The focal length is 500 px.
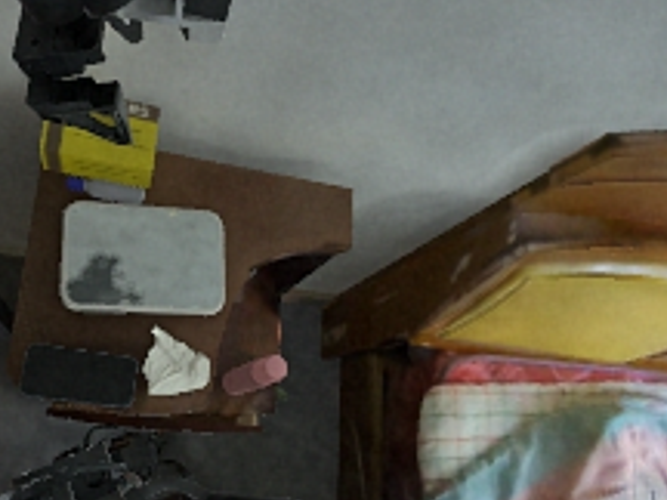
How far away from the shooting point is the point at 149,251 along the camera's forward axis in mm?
668

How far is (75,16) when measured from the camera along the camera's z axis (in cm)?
31.7

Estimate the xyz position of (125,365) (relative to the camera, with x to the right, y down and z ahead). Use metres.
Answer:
(-0.287, 0.157, 0.603)

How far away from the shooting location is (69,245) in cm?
62.0

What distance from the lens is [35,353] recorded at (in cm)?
55.8

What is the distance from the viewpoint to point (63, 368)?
56.7cm

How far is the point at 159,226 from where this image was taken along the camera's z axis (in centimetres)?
68.6

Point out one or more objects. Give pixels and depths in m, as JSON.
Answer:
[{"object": "white crumpled tissue", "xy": [162, 371], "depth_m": 0.627}, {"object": "black phone", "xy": [91, 384], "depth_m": 0.576}, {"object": "rounded rectangular slab", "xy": [143, 276], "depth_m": 0.651}]

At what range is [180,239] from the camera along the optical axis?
69.4cm

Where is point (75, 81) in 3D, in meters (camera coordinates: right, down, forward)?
(-0.182, -0.112, 0.330)

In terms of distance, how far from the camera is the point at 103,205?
661 mm
